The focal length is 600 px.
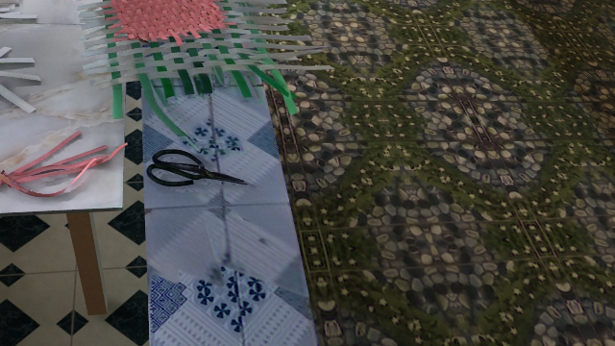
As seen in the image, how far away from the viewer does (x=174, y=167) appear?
1.012m

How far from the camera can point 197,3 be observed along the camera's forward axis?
1340 millimetres

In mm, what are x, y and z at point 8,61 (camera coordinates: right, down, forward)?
(-650, -243, 1310)

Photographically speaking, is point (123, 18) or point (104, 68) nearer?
point (104, 68)

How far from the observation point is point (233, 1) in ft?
4.529

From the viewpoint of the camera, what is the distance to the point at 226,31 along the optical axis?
1295mm

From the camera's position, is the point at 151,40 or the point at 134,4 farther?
the point at 134,4

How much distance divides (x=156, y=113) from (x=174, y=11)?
1.112ft

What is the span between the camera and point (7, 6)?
4.794ft

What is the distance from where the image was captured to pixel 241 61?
123.1 cm

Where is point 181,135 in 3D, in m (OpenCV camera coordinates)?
(-0.221, -0.065, 1.056)

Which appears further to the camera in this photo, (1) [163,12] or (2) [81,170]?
(1) [163,12]

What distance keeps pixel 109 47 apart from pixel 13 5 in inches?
16.67

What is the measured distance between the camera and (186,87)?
1.157 meters

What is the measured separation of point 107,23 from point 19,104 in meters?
0.245

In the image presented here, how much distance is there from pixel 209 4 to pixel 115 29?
21.2 centimetres

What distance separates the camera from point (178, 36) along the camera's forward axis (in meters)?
1.244
